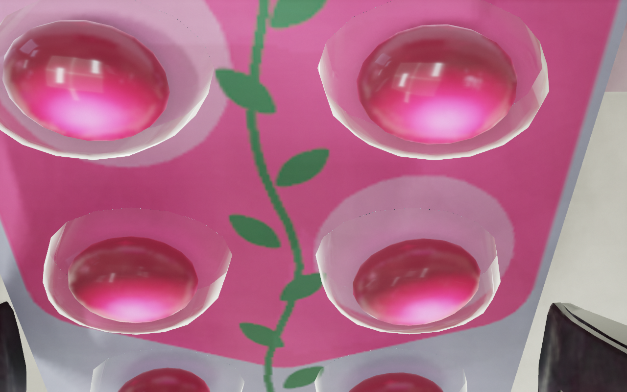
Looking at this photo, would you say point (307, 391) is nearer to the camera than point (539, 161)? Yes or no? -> no
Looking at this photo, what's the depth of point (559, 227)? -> Roughly 83 mm from the viewpoint.
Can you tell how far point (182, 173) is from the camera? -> 77 mm.
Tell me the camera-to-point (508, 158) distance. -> Its depth is about 76 mm.
